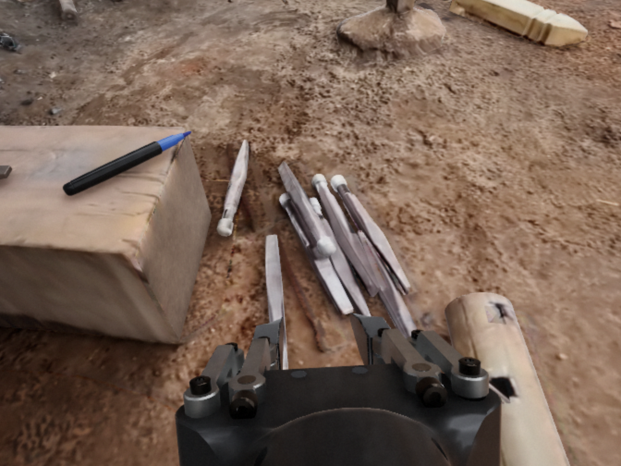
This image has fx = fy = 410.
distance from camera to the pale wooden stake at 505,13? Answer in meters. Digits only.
0.930
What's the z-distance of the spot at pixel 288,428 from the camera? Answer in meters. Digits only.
0.090
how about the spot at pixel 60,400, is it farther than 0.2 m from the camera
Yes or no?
Yes
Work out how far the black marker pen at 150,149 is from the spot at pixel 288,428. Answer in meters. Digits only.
0.385
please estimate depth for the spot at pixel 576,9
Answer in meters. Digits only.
1.024
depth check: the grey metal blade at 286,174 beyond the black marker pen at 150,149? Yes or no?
Yes
